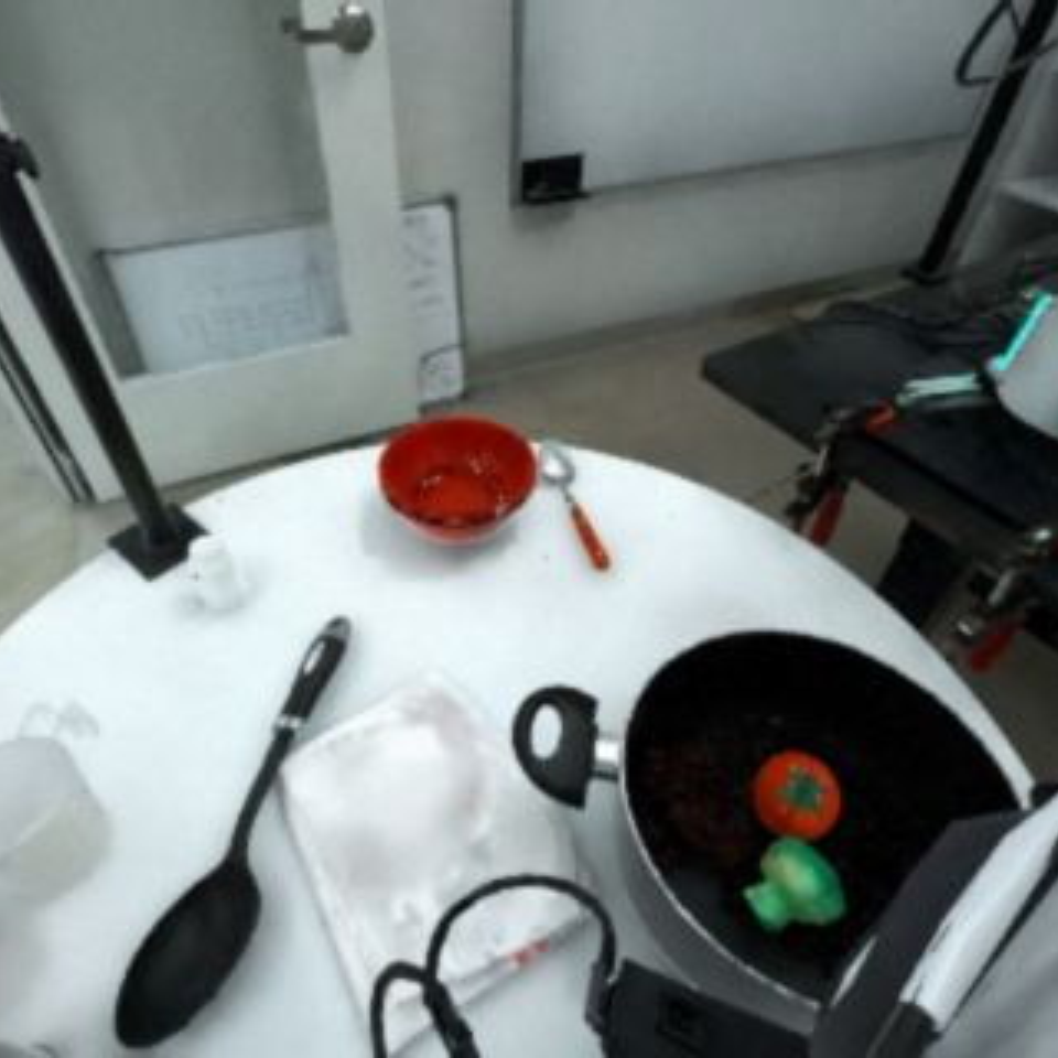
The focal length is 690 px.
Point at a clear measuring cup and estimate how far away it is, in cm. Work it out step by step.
Location: (57, 824)
Edges: (19, 724), (19, 891)
Apparent span = 891 − 724 = 167 px
True span ≈ 10.8 cm
Depth = focal length × true span ÷ apparent span = 690 × 10.8 ÷ 167 = 44.6 cm
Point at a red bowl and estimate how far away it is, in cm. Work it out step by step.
Location: (451, 451)
Edges: (376, 467), (534, 467)
Apparent span = 534 − 376 = 158 px
True span ≈ 16.4 cm
Depth = focal length × true span ÷ apparent span = 690 × 16.4 ÷ 158 = 71.6 cm
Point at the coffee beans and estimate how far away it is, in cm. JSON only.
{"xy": [755, 748], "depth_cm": 55.1}
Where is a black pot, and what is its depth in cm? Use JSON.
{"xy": [689, 900], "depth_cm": 47.8}
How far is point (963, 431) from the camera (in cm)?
70.8
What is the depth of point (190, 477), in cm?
192.0
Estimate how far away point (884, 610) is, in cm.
66.8
